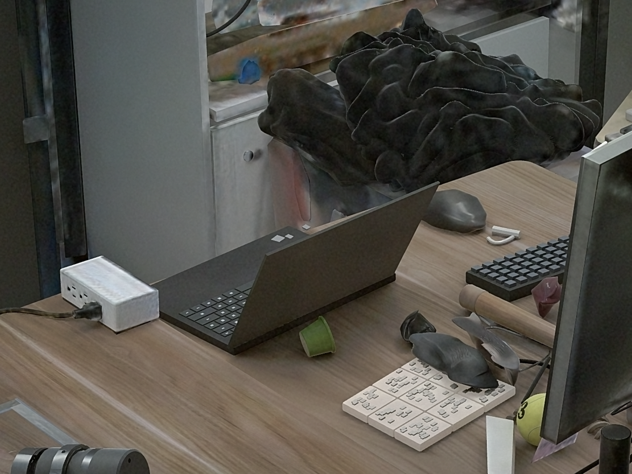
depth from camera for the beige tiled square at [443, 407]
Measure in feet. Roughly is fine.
10ft
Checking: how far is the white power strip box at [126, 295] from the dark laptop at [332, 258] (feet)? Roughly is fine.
1ft
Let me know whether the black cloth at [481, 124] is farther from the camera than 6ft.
yes
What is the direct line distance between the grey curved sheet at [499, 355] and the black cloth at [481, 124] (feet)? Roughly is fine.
3ft
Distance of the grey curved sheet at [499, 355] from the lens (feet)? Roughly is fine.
10ft
